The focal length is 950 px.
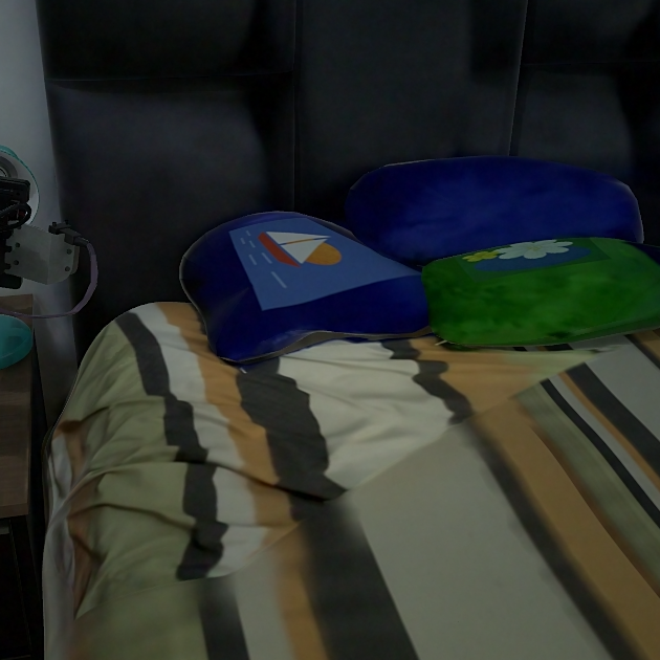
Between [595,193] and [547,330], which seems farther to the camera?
[595,193]

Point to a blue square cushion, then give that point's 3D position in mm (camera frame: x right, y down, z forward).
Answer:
(260,299), at (-86, -38, 1175)

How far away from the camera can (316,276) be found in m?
1.207

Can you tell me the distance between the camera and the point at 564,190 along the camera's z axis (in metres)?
1.278

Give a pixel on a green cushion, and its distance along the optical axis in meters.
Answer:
(628,300), 1.182 meters

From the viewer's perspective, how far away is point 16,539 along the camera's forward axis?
102.1cm

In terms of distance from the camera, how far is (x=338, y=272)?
1.212 m

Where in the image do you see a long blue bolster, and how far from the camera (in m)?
(529,206), 1.259 m

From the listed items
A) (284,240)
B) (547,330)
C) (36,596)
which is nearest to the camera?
(36,596)

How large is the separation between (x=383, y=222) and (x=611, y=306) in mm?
314

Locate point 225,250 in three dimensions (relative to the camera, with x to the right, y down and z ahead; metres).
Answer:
(-0.137, -0.104, 1.256)

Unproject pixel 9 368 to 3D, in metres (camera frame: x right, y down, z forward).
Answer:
(-0.412, 0.049, 1.227)

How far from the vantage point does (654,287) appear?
1.200 meters

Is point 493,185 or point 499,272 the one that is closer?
point 499,272

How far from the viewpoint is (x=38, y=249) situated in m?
0.999

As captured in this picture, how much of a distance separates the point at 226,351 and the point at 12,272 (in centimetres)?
25.2

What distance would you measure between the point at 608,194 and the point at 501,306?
25.3cm

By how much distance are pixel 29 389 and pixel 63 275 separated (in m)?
0.225

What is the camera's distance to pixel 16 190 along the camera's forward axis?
995 mm

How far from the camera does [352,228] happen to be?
1291mm
